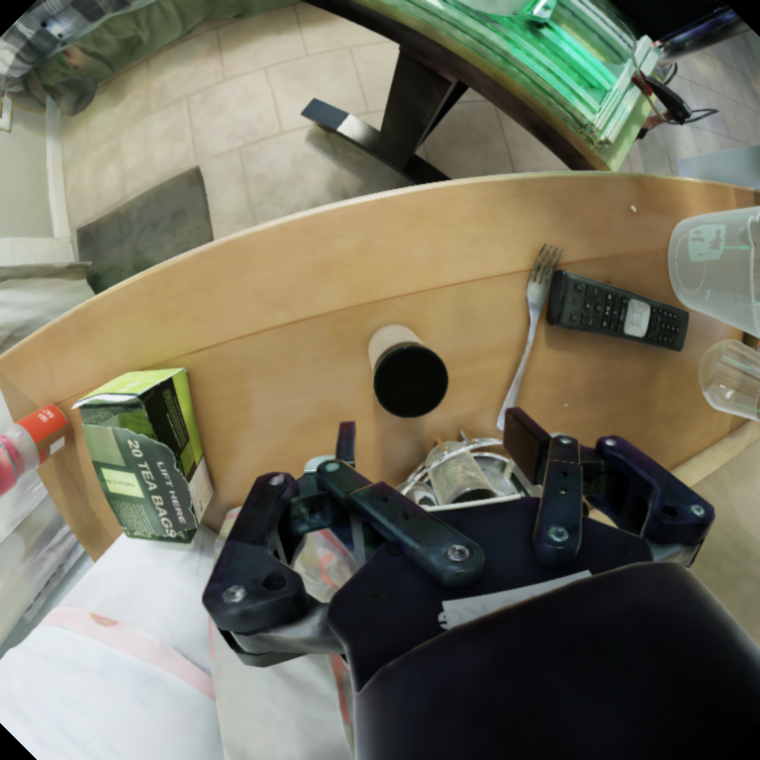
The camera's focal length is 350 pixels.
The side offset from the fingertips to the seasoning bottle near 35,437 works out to 0.366 metres to the left.
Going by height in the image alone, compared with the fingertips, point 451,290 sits higher.
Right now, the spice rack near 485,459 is 0.181 metres from the gripper tips.
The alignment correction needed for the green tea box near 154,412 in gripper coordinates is 0.186 metres to the left and 0.014 metres down.
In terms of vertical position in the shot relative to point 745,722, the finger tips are further up.
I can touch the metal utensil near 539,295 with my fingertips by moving 0.124 metres to the right, 0.061 metres up and 0.132 metres forward.
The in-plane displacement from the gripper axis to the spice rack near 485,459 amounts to 0.084 metres to the right and 0.097 metres down.
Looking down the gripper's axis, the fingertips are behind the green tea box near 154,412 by 0.057 metres.
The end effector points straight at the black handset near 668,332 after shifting 0.284 metres to the right and 0.038 metres up.
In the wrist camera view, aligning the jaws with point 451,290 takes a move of 0.042 metres to the right and 0.061 metres up.
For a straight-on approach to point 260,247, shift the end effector 0.114 metres to the left and 0.098 metres up.
